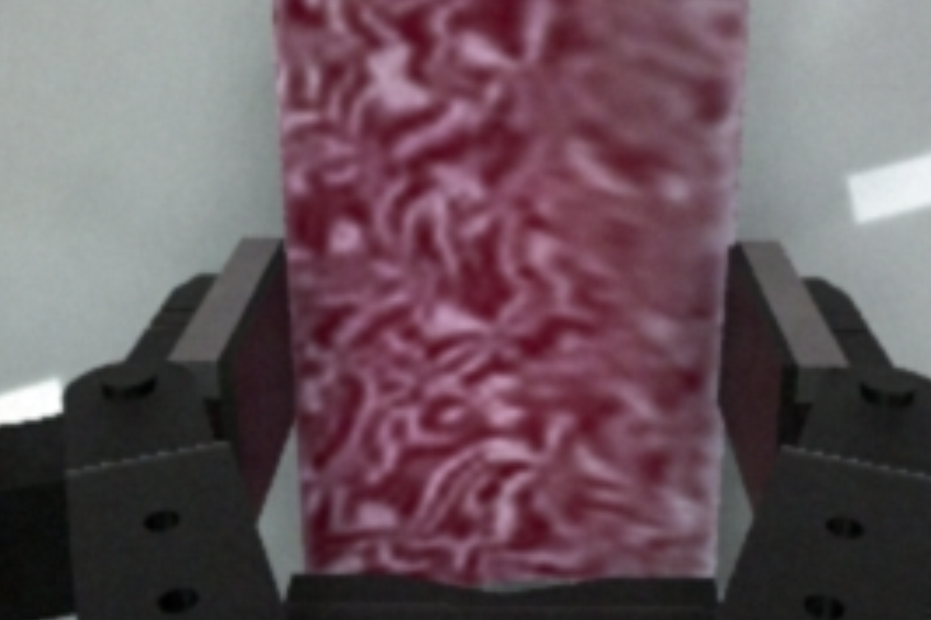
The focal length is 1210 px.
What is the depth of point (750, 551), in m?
0.080
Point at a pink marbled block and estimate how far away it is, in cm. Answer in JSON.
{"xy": [495, 295], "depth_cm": 15.7}
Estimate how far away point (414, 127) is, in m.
0.147
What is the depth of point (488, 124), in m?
0.150
